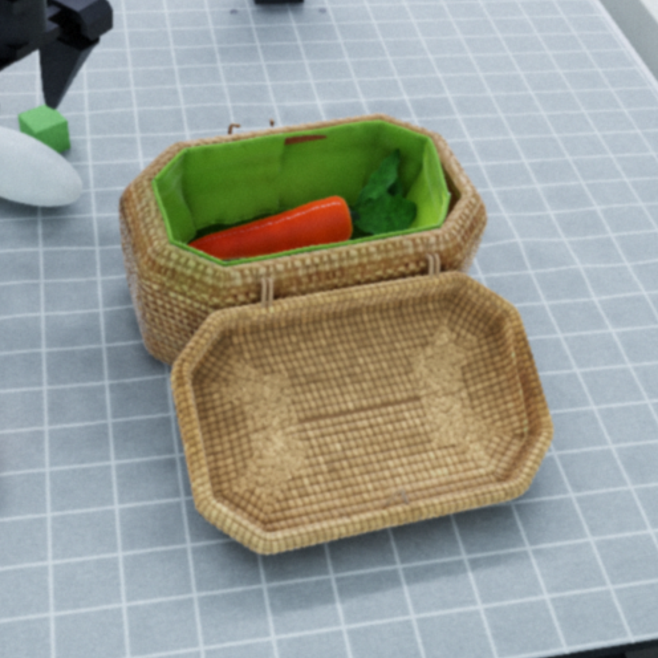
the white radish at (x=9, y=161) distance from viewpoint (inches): 33.9
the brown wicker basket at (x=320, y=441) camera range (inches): 28.6
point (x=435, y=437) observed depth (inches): 29.3
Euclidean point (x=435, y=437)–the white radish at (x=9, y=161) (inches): 17.1
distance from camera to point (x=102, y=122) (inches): 39.0
